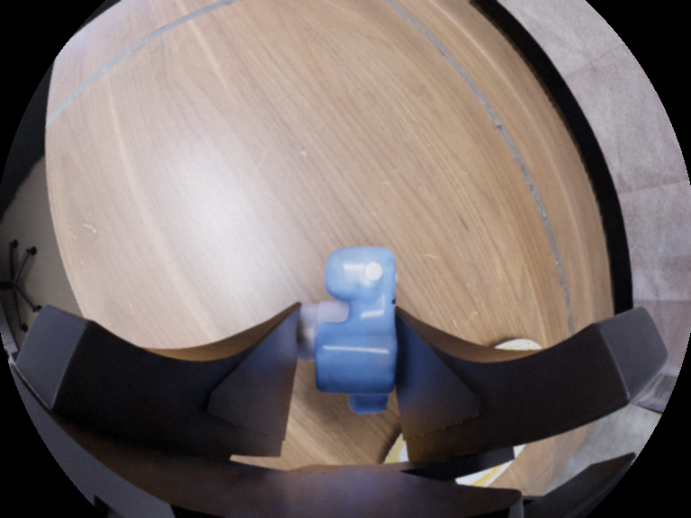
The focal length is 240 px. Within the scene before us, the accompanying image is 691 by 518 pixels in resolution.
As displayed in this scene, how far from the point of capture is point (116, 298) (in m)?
0.129

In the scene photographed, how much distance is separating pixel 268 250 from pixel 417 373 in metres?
0.124

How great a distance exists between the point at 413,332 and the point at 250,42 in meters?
0.267

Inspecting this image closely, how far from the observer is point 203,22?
13.9 cm

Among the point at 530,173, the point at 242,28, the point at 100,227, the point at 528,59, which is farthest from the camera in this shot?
the point at 528,59

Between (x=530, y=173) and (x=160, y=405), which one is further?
(x=530, y=173)

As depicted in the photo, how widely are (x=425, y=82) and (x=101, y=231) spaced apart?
0.328m

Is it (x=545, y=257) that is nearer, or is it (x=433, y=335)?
(x=433, y=335)

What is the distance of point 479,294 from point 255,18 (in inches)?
14.27

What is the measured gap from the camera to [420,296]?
0.186m

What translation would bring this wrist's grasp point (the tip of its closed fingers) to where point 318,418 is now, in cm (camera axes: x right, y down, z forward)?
(-2.0, 10.2, 3.7)

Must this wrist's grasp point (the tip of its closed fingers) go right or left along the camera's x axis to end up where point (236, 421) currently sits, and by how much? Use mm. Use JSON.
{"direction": "left", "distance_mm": 25}

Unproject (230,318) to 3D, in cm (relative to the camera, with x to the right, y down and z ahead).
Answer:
(-8.0, 4.2, 15.3)

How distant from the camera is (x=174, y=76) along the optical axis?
13.8 centimetres

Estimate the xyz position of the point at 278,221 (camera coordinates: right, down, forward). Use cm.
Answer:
(-4.6, -2.6, 16.2)

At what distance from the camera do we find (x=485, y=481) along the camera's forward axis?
20.3 cm

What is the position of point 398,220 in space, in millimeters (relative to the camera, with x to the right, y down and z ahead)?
(40, -29, 182)

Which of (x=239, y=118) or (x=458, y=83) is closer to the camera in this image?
(x=239, y=118)

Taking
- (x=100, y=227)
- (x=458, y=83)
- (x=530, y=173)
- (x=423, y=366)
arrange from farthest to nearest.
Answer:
(x=530, y=173) > (x=458, y=83) > (x=100, y=227) > (x=423, y=366)

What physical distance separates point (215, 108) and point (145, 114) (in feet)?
0.234

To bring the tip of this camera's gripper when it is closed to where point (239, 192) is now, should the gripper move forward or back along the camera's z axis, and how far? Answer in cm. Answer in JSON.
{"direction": "forward", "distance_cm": 2.6}

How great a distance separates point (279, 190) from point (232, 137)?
0.058 metres

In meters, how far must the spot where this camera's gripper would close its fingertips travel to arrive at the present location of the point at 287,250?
0.060

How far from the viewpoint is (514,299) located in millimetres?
214

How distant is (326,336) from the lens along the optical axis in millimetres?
91

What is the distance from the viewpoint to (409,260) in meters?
0.184

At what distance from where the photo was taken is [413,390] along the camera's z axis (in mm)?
76
